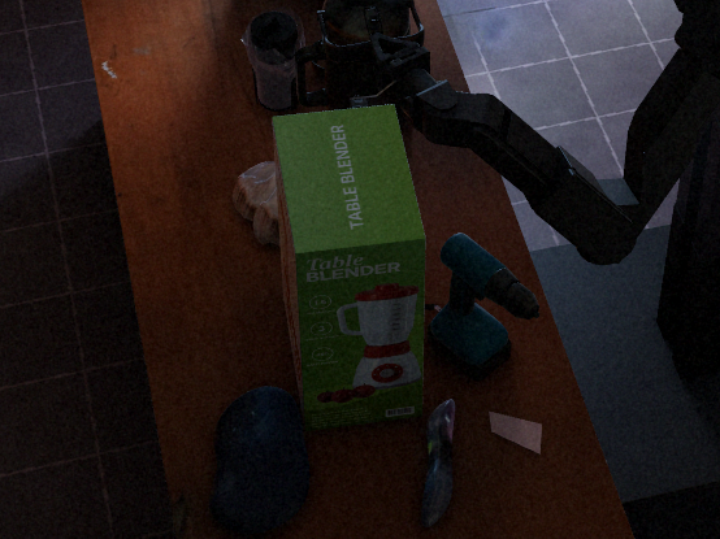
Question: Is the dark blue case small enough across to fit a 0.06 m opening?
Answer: No.

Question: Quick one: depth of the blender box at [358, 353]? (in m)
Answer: 2.51

